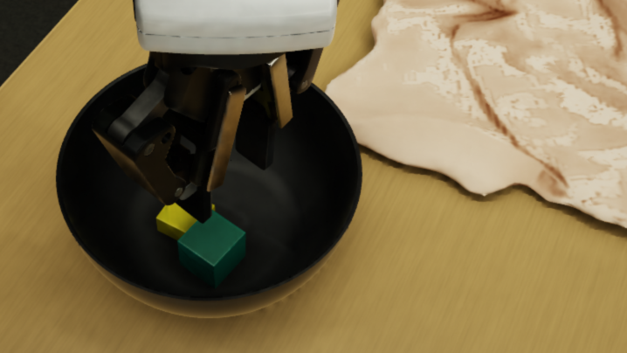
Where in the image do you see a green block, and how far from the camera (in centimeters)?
(210, 264), 52.5 centimeters

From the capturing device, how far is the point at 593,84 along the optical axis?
63.3 centimetres

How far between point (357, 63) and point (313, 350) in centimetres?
21.0

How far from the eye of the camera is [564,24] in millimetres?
661

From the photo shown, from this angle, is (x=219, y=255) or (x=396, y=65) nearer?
(x=219, y=255)

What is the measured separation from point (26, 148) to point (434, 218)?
10.48 inches

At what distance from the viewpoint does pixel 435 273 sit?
1.864 feet

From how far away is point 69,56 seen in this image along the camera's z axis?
0.649 m

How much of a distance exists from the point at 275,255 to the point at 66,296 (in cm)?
12.5

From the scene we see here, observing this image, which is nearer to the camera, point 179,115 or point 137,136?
point 137,136

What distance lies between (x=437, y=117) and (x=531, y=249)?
4.15 inches

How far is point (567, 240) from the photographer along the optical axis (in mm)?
588

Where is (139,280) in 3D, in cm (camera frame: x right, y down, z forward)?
(-10.1, 6.0, 54.0)

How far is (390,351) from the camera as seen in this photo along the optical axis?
1.762ft

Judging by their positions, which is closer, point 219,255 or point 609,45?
point 219,255

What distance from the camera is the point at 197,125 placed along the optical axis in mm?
429

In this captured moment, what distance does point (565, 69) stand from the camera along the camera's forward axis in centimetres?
63.9

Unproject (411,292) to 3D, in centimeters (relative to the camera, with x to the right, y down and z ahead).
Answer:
(5.9, 7.0, 56.0)
